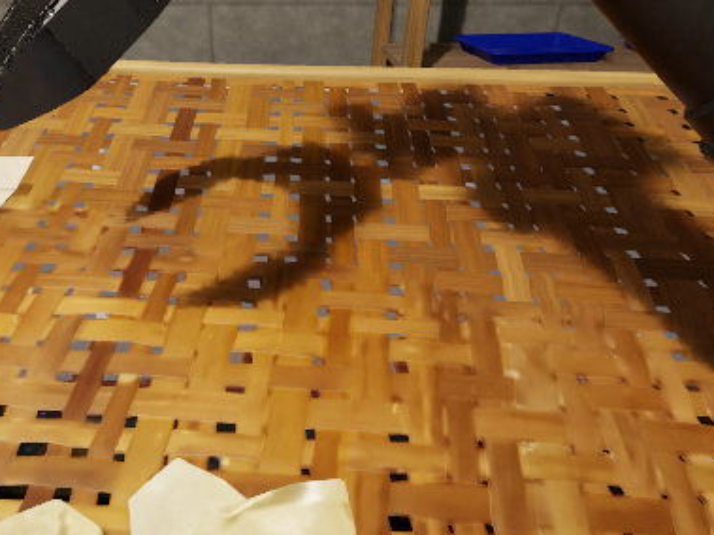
How much distance lies between the spot at (575, 123) and the spot at (379, 6), point to point (centimetres)? Use a full sentence.
The distance from the spot at (575, 123) to the spot at (379, 6) is 122.1 centimetres.
Could you estimate how far the spot at (443, 520) is from the camera (centimetres)? Use a full sentence.
Looking through the camera, the spot at (443, 520) is about 29.2 centimetres away.
Which is the more distant of the spot at (379, 6) and the spot at (684, 266)? Use a full sentence.
Between the spot at (379, 6) and the spot at (684, 266), the greater distance from the camera belongs to the spot at (379, 6).
How long would a straight line from the spot at (684, 266) to the spot at (228, 221) be (centimetres)? Use a full sentence.
The direct distance between the spot at (684, 266) and the spot at (228, 221) works out to 34.4 centimetres.
What distance separates the spot at (575, 123) from the camera (centimetres)? Use a full sentence.
The spot at (575, 123) has a depth from the camera of 59.8 centimetres.
What's the 3D distance the spot at (443, 520) to the spot at (338, 251) (centimetres)? Use a full sentence.
As the crow flies, the spot at (443, 520) to the spot at (338, 251) is 21.5 centimetres.
